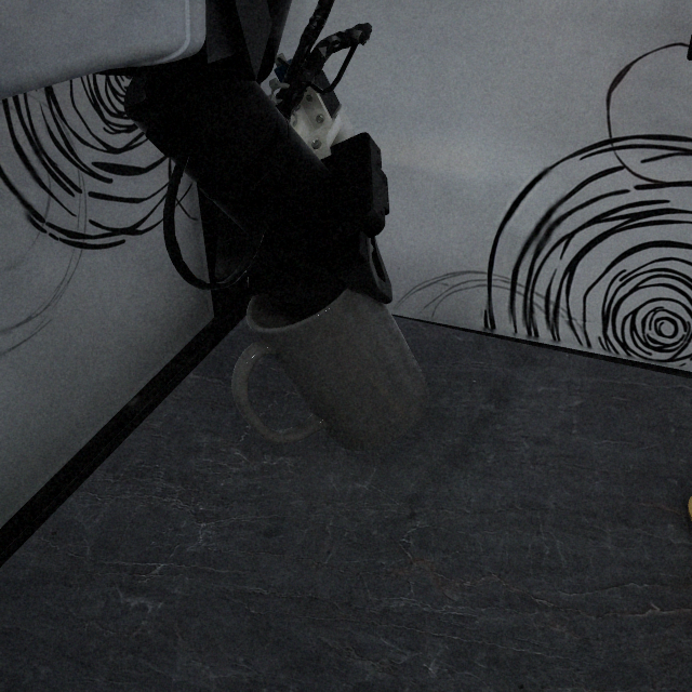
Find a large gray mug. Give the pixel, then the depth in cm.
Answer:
(317, 349), 52.2 cm

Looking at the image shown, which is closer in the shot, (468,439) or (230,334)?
(468,439)

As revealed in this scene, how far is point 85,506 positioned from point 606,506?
1.236 feet

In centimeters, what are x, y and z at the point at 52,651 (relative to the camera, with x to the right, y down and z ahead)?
(-18.0, 18.7, 53.3)

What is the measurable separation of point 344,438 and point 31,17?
1.253 feet

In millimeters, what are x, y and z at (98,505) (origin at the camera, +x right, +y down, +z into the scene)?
(-181, 117, 637)

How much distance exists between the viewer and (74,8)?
0.249m

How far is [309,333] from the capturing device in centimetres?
51.4

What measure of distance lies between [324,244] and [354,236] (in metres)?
0.022

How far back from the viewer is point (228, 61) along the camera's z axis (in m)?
0.377

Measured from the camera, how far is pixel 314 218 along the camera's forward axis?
46.1 cm

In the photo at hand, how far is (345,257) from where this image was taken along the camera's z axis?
0.473m

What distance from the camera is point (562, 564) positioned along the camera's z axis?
58.1 cm

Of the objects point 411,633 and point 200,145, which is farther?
point 411,633

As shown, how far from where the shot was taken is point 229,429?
705 mm

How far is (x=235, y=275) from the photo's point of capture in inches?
16.95

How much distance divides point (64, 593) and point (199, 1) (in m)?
0.403
